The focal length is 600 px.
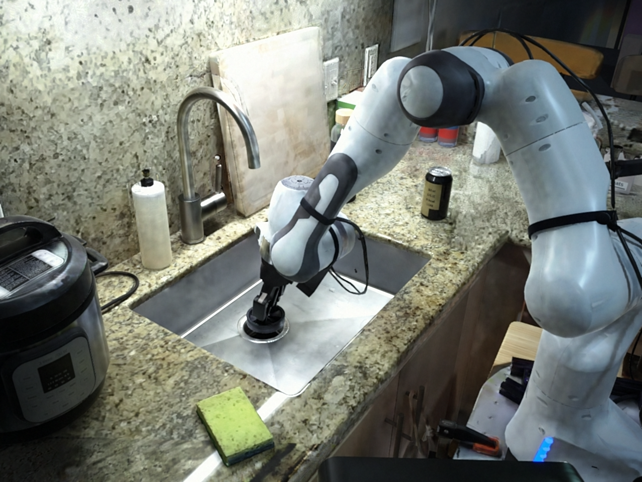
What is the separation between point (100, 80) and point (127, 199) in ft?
0.809

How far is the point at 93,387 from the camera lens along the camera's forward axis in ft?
2.813

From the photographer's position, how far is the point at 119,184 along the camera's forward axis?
118.3 cm

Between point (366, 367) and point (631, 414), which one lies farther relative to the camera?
point (631, 414)

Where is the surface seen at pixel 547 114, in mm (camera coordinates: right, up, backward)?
(285, 159, -756)

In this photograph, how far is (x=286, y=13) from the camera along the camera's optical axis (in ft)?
4.748

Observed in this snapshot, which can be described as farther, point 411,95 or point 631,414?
point 631,414

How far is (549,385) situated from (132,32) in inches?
36.32

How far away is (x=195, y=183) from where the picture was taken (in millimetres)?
1367

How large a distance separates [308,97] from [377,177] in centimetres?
62.3

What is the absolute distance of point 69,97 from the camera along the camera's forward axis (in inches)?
40.67

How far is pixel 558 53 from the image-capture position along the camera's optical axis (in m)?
2.227

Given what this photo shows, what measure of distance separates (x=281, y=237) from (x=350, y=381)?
10.61 inches

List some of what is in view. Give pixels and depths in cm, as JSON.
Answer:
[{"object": "black drink can", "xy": [441, 187], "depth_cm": 138.7}, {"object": "silver faucet", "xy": [189, 187], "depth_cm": 126.6}, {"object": "white soap bottle", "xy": [154, 236], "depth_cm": 119.1}, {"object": "yellow green sponge", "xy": [221, 424], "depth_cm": 86.5}, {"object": "black sink drain stopper", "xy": [279, 318], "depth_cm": 131.8}]

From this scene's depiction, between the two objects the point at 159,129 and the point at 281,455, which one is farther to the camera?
the point at 159,129

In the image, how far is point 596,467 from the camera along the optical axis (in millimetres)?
880

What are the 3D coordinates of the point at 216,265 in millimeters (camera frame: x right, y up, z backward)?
(-229, -55, -1326)

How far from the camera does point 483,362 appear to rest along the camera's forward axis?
1655mm
